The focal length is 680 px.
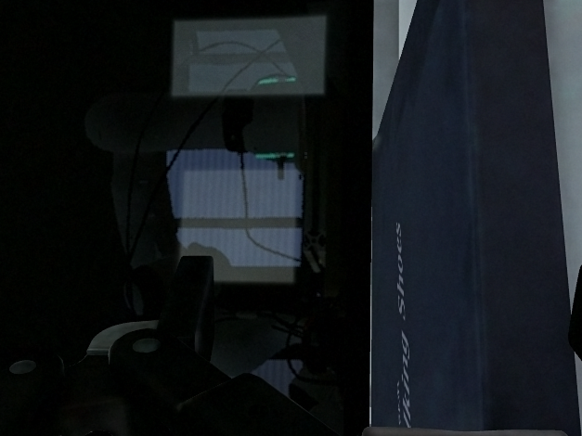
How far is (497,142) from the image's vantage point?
0.213 m

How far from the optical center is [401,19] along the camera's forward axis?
70.2cm

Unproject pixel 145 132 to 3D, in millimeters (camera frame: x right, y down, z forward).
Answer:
(-113, -67, 531)

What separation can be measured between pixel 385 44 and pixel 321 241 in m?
0.349

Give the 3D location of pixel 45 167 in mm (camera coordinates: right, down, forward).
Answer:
(-192, -40, 533)

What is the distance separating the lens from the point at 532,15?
8.86 inches

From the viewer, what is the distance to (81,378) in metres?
0.112

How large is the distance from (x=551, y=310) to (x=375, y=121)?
57.3 centimetres

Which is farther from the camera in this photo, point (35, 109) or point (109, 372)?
point (35, 109)

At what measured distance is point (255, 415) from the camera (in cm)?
9.1

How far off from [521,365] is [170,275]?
1.165 feet

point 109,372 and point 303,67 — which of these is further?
point 303,67

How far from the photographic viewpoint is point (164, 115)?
20.96 inches

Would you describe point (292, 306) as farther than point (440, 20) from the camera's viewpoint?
Yes

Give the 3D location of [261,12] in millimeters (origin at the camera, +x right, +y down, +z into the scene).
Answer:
(-23, -162, 540)

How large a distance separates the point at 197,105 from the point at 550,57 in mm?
329

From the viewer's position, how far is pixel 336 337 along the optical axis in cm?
49.3

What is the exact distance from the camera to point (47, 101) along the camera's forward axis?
0.542 metres

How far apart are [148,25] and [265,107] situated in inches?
4.67

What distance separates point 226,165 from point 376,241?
0.139 m

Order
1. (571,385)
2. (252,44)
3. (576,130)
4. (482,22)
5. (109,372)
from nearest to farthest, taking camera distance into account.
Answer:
1. (109,372)
2. (571,385)
3. (482,22)
4. (576,130)
5. (252,44)

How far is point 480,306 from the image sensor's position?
0.650 feet

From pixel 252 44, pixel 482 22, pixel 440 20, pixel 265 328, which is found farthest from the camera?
pixel 252 44
